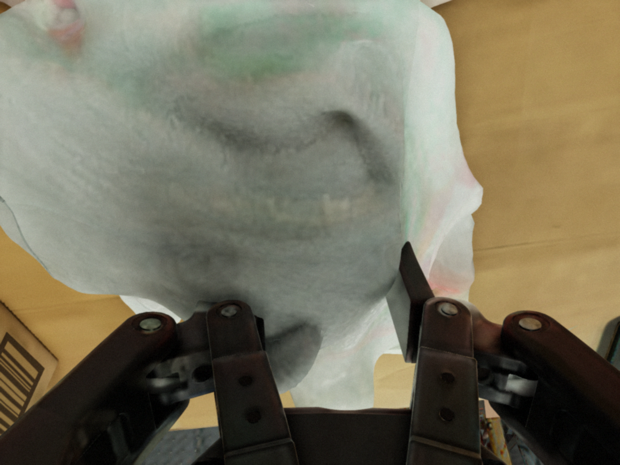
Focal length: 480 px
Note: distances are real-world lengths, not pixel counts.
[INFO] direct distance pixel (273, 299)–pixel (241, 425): 1.9 inches
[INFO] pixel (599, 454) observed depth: 3.8 inches
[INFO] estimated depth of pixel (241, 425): 3.4 inches
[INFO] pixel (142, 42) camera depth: 5.0 inches
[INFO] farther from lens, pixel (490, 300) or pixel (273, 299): Pixel (490, 300)
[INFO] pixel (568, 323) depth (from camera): 11.6 inches
